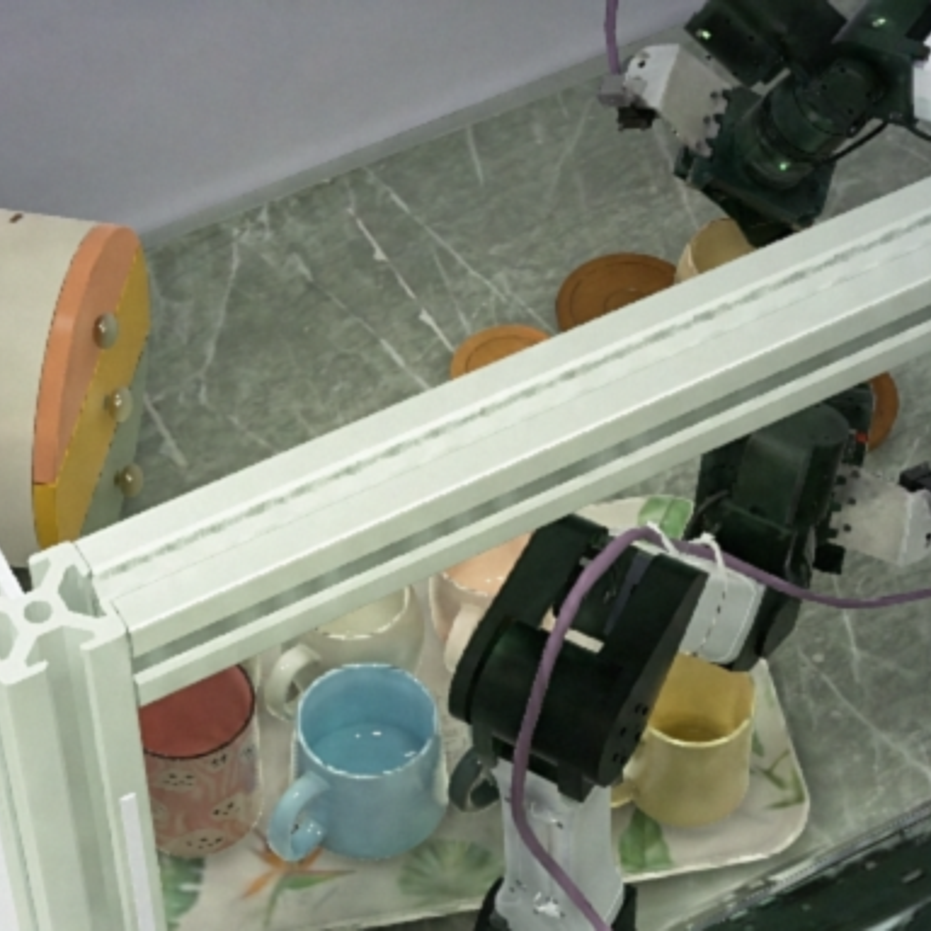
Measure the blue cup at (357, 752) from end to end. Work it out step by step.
True span ≈ 12.6 cm
Edges: (357, 662), (357, 857)
Span in the image = 857 − 662 = 195 px
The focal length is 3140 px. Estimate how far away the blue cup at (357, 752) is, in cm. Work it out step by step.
Depth = focal length × true span / span in the image = 3140 × 12.6 / 195 = 202.9 cm
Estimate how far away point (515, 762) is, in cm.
160.9
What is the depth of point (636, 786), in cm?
204.6
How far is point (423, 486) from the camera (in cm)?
96.0
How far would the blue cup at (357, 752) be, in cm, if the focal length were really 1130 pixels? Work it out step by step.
Depth = focal length × true span / span in the image = 1130 × 12.6 / 195 = 73.0 cm
